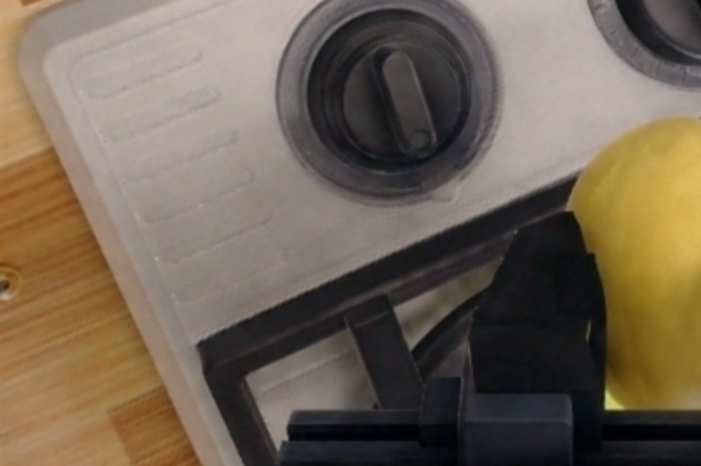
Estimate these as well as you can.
the stove knob located at <388, 76> depth estimate - 9 in
